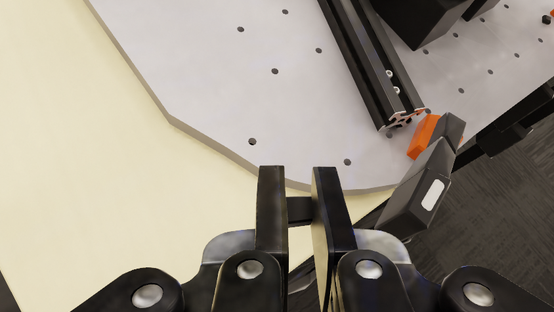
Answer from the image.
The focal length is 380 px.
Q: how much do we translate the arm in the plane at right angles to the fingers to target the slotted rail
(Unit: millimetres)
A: For the TCP to aim directly at the slotted rail, the required in-plane correction is 50 millimetres right and 20 millimetres up.
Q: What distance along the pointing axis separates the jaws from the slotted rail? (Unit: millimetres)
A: Moving straight along its axis, the tool tip reaches the level of the slotted rail after 189 millimetres.
